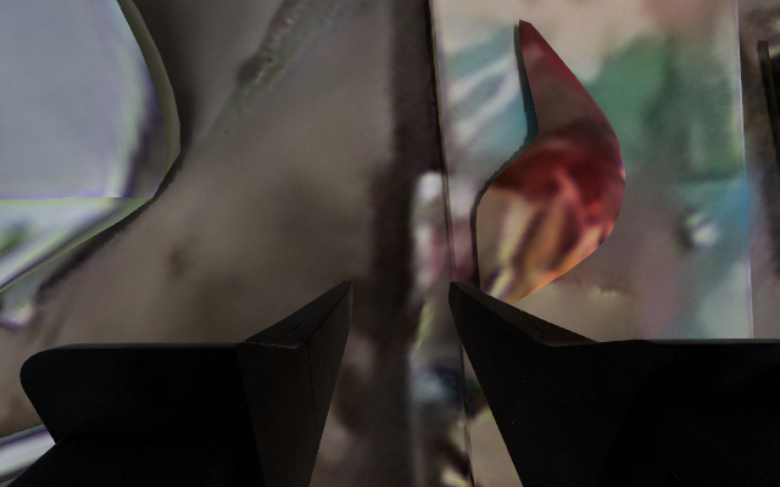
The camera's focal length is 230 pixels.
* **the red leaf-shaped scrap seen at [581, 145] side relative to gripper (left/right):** Right
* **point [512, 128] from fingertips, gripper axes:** 87 millimeters right, 82 millimeters up, 85 millimeters forward
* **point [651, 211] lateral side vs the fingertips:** Right
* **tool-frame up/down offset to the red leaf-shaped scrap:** 69 millimeters up
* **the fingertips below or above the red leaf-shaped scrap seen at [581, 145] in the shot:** Below
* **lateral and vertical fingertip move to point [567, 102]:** 115 millimeters right, 96 millimeters up
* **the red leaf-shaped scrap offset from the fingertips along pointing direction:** 57 millimeters
